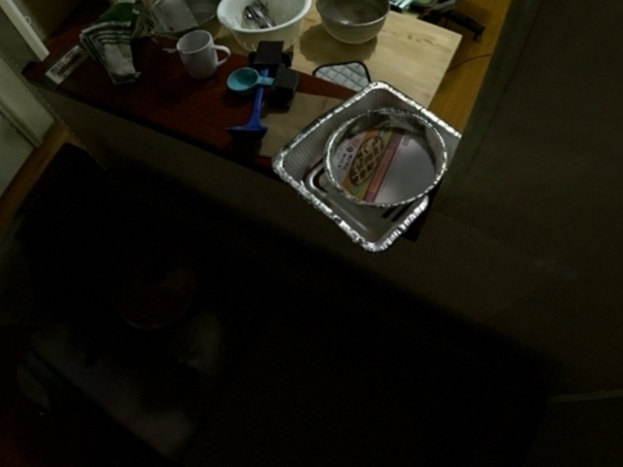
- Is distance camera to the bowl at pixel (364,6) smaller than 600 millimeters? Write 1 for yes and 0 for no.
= 0
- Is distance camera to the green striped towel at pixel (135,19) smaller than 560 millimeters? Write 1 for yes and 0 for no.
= 0
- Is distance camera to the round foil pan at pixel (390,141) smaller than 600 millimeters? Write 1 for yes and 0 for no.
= 0
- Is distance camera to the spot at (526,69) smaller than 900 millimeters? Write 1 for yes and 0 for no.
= 1
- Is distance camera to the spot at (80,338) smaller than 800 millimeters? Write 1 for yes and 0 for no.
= 0
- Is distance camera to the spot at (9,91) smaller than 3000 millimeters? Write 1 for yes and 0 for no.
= 1
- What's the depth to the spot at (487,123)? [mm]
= 503
